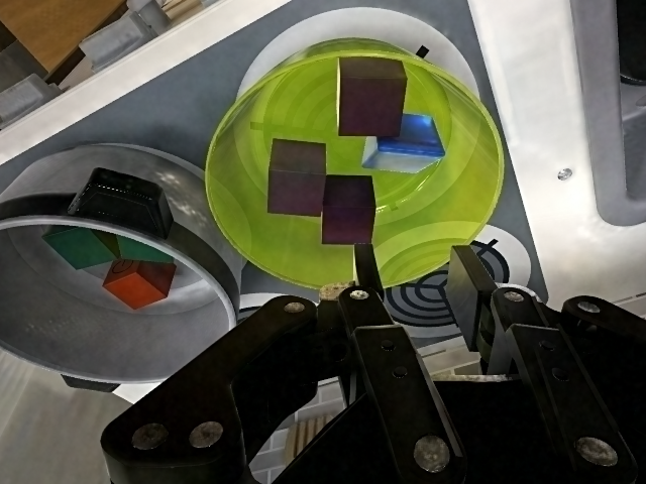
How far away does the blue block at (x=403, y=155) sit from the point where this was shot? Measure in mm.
Depth: 188 millimetres.

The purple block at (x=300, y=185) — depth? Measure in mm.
Around 202 millimetres.

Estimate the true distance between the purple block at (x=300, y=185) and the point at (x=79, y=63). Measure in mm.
It comes to 284 millimetres.

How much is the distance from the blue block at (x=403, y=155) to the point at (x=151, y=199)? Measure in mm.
I'd say 100 millimetres.

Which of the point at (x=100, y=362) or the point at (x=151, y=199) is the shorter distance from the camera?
Should be the point at (x=151, y=199).

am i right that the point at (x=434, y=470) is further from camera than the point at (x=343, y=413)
no

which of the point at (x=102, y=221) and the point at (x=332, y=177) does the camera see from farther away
The point at (x=332, y=177), it's more distant.

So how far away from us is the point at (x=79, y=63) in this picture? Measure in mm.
About 379 millimetres from the camera.

